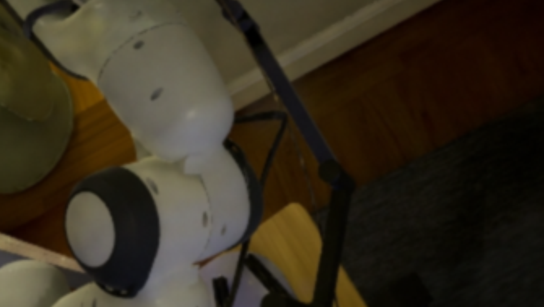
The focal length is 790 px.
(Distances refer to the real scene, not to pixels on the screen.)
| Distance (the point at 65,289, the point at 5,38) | 151 centimeters. |
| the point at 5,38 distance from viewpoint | 231 centimeters. |
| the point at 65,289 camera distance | 99 centimeters. |
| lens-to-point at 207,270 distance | 134 centimeters. |
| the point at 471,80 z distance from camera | 206 centimeters. |
